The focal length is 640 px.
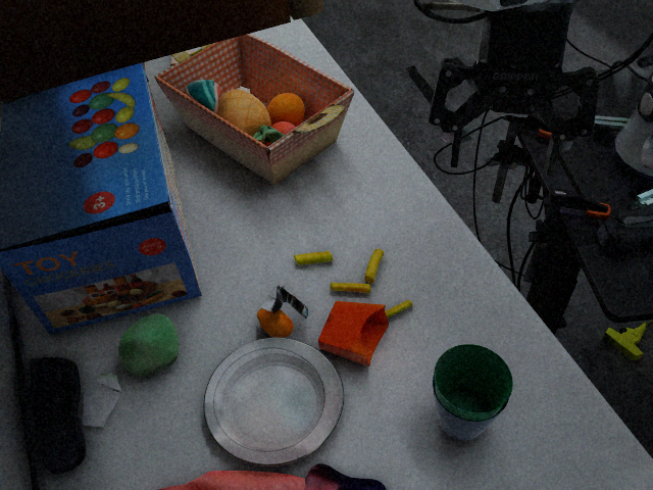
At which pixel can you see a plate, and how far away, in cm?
(258, 427), 72.5 cm

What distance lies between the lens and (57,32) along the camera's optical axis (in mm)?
310

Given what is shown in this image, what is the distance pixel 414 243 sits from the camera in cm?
89.7

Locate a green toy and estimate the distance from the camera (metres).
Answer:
(136,345), 0.736 metres

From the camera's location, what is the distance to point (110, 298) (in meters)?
0.796

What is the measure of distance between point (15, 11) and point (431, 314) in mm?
624

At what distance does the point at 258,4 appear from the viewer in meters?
0.344

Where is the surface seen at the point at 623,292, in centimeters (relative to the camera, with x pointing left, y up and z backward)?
(-46.0, -7.3, -99.0)

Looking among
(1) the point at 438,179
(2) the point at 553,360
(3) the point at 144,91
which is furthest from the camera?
(1) the point at 438,179

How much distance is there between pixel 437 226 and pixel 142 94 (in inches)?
17.33

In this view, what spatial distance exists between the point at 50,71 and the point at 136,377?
1.714ft

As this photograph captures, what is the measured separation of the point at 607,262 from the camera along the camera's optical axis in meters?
1.028

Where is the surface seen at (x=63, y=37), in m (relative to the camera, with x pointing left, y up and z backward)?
(0.128, 0.101, -0.313)

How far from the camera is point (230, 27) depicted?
34.6cm

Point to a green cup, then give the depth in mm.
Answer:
(471,397), 723 mm

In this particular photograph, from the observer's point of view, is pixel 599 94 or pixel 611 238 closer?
pixel 611 238

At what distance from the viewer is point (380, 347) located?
790 mm

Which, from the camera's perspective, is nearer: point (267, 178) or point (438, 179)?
point (267, 178)

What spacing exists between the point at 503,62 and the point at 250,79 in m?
0.635

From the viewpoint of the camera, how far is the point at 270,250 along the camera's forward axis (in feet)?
2.940
